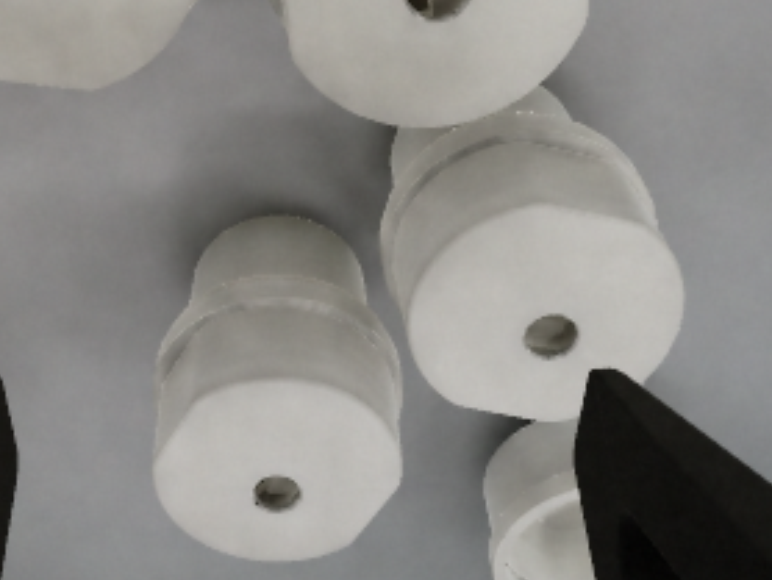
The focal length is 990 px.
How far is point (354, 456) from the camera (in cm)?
17.5
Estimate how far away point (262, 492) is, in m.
0.182
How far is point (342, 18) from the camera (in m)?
0.135
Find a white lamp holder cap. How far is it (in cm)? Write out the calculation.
Location: (573, 234)
Edge pixels: (403, 319), (655, 218)
Size in pixels = √((655 - 403)² + (319 - 218)²) = 271 px
True size ≈ 4.4 cm
Depth = focal length · true size / size in pixels = 990 · 4.4 / 271 = 16.1 cm
